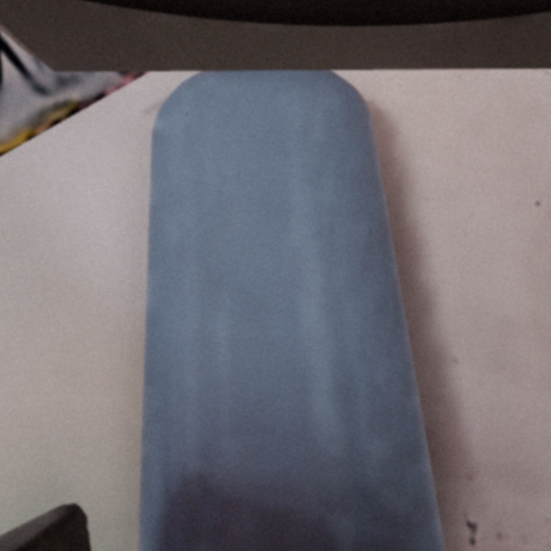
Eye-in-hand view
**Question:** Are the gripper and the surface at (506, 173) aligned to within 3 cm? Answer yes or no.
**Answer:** No.

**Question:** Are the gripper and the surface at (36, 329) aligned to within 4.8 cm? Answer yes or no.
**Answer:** No.

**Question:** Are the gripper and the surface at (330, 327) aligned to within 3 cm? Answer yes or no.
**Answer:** Yes.

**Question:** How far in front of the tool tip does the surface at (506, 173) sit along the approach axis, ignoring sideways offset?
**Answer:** ~12.0 cm.

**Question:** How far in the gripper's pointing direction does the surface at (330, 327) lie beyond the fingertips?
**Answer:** ~4.6 cm.

